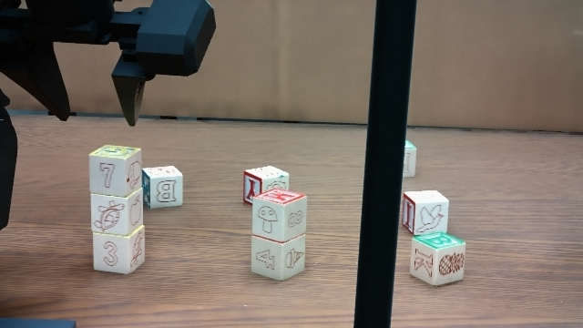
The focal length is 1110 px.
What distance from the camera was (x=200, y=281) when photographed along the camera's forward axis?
2.702 ft

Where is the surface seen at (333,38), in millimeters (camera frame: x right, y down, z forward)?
(48, -143, 1266)

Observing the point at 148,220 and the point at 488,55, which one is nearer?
the point at 148,220

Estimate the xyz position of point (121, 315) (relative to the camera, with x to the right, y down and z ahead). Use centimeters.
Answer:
(-11.6, 10.4, 75.9)

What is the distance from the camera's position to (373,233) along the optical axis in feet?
1.656

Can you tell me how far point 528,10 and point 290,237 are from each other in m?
0.552

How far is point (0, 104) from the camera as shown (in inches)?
24.04

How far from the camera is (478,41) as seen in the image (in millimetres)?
1262

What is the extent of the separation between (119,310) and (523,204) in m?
0.426

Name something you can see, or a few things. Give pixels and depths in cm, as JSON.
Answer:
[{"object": "white block", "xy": [430, 214], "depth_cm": 93.0}]

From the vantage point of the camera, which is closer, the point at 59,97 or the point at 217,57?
the point at 59,97

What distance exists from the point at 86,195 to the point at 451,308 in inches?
15.15

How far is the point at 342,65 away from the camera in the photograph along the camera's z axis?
1274mm

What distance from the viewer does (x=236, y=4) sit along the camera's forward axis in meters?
1.260

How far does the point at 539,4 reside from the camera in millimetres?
1248

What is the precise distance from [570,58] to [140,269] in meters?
0.635

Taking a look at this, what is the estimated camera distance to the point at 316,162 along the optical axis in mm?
1143

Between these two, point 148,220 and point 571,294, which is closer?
point 571,294
